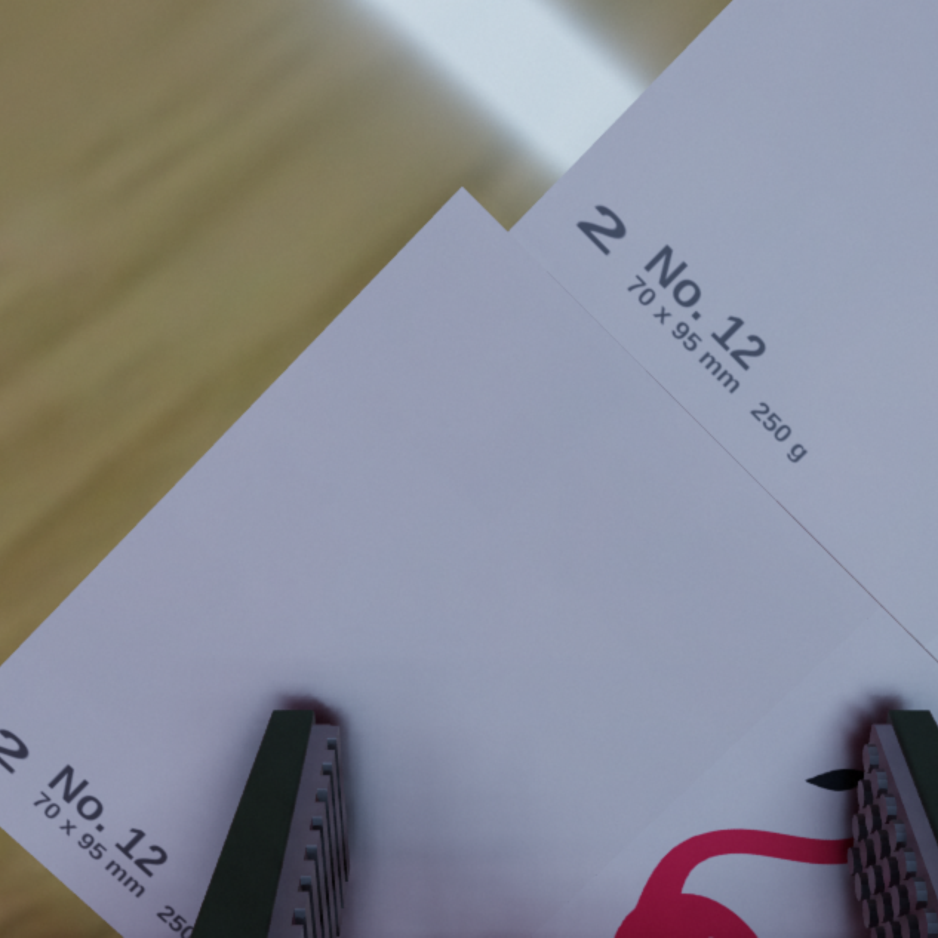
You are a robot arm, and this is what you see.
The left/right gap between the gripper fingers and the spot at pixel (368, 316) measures 2.7 cm to the left.
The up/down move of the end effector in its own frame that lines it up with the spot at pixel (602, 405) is 4.1 cm up.
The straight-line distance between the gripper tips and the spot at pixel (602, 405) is 4.4 cm.
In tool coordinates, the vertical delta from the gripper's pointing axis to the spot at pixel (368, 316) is 5.1 cm up.
